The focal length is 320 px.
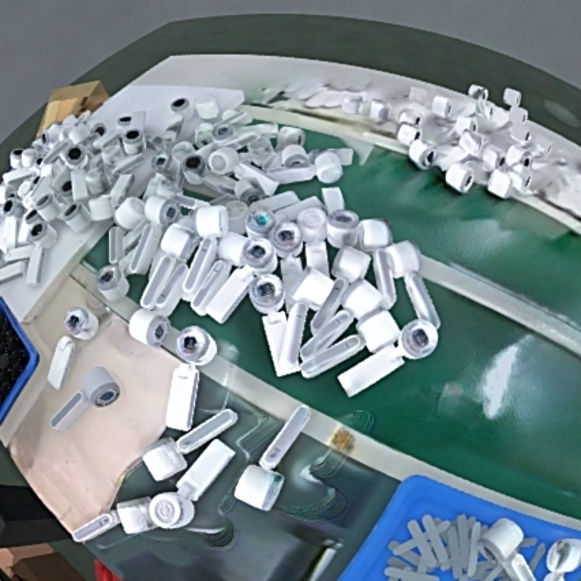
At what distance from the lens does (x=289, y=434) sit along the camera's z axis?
0.423 m

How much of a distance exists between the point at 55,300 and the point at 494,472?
942mm

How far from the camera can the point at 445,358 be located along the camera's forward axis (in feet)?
1.646

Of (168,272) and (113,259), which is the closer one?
(168,272)

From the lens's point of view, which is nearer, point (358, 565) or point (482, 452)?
point (358, 565)

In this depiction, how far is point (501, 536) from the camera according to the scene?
299 mm

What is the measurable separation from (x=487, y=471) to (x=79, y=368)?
29.75 inches

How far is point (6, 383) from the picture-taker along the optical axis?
475mm

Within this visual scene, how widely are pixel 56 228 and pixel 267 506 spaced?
795 mm

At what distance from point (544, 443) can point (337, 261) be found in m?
0.512

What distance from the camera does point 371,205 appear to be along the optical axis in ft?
2.187

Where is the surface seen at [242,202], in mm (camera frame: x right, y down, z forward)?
(-95, -177, 626)

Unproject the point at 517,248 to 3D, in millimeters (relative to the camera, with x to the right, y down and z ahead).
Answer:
(502, -83, 588)

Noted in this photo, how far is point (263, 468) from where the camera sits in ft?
1.370

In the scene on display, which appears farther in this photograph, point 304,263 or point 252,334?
point 304,263

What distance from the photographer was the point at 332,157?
66.5 centimetres

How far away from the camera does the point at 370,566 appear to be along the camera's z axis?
34.5 cm

